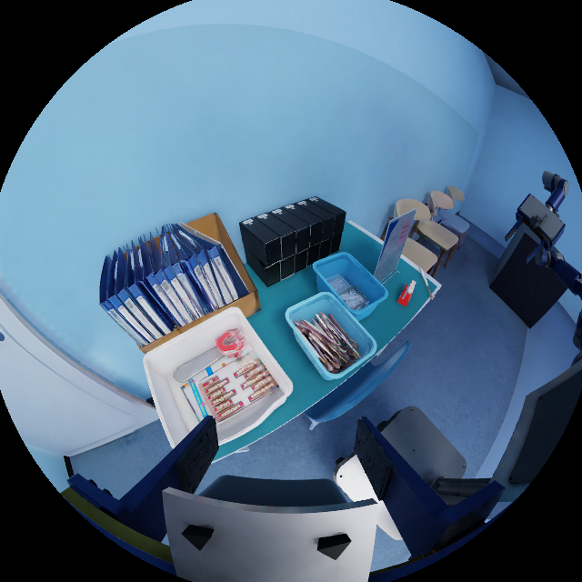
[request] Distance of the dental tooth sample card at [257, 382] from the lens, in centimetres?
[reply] Roughly 53.7 cm from the viewpoint.
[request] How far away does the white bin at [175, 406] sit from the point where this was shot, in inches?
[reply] The white bin at [175, 406] sits about 18.3 in away.
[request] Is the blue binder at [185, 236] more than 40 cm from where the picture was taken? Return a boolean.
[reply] true
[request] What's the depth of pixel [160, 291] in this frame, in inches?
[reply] 17.5 in or so.
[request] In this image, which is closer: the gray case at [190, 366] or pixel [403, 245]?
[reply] The gray case at [190, 366] is in front.
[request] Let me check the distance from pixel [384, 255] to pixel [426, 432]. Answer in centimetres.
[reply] 84.4 cm or so.
